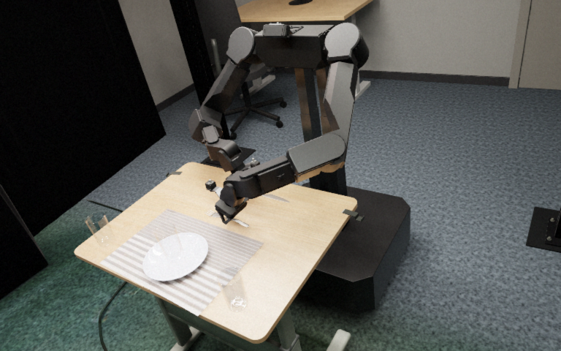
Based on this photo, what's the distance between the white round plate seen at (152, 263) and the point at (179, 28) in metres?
1.9 m
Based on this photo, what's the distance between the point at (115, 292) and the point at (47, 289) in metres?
0.4 m
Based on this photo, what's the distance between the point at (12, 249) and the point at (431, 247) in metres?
2.3 m
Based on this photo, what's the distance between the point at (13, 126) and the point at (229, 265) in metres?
2.1 m
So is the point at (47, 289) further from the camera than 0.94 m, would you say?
Yes
